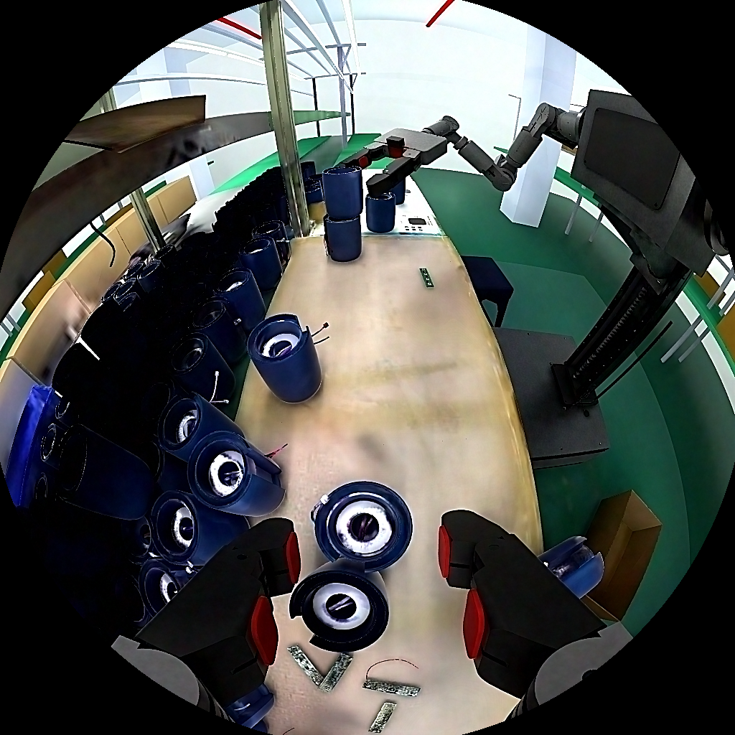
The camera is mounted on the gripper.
**Is point <449, 415> at less than 48 centimeters from the camera?**
Yes

**Let me know the depth of point <368, 308>.**
Roughly 51.8 centimeters

**Give me the depth of point <243, 307>.**
Roughly 46.4 centimeters

**Find the distance between point <242, 357> and the camera.**
Roughly 48.4 centimeters

**Point <242, 357> and point <368, 308>: distance?**
Roughly 27.3 centimeters

**In this picture, how far from the camera is point <537, 509>?**
Roughly 28.6 centimeters

**In the actual world, point <237, 247> is how far from point <537, 509>?**
Roughly 79.0 centimeters

